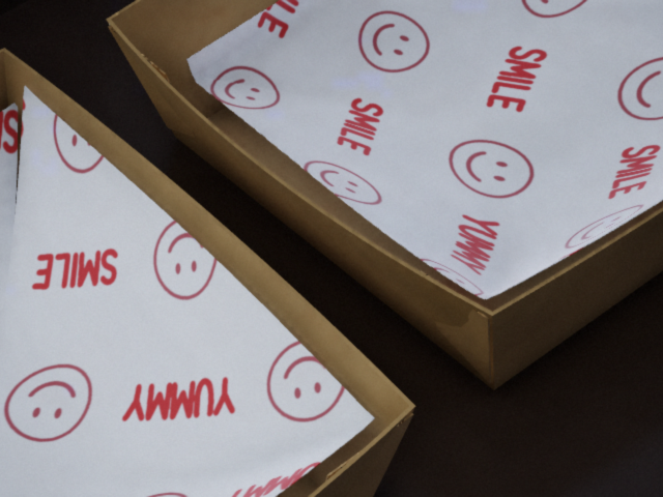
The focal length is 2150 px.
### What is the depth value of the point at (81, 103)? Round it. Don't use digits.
Fifty-two centimetres

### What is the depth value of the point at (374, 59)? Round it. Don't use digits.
Fifty-one centimetres

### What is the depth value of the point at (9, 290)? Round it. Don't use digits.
Forty-six centimetres

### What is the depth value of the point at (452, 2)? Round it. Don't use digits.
Fifty-two centimetres

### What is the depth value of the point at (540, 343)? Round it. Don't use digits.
Forty-four centimetres

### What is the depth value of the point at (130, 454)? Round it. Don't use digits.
Forty-three centimetres

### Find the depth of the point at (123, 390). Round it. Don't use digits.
Forty-four centimetres

